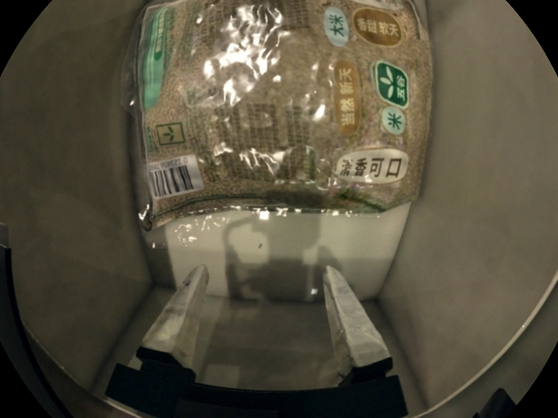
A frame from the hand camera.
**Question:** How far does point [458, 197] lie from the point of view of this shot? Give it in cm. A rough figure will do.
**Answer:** 11

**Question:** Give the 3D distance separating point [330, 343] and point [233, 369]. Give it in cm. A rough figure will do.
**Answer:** 9

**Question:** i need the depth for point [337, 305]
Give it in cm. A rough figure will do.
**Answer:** 10

